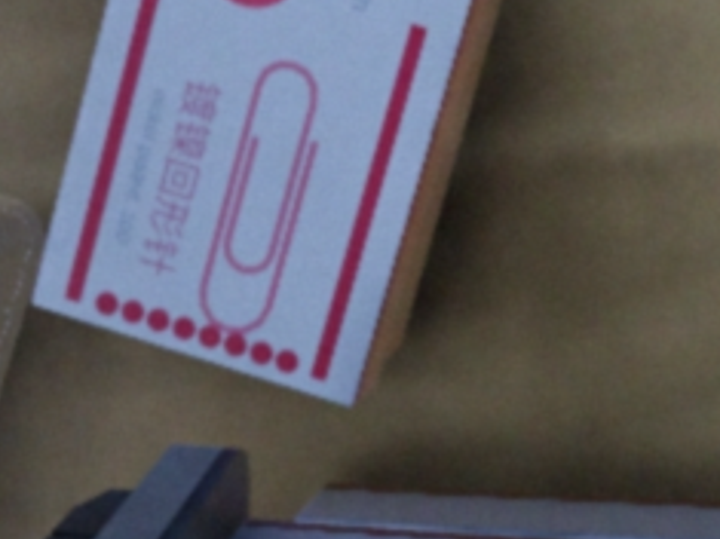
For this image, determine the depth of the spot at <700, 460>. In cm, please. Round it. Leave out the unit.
19
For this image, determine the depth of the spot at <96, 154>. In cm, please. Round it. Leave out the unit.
17
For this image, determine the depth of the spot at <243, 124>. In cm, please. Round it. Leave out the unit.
17
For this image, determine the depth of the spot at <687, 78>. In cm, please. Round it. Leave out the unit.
19
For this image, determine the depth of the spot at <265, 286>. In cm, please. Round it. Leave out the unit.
17
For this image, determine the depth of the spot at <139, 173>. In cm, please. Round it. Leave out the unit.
17
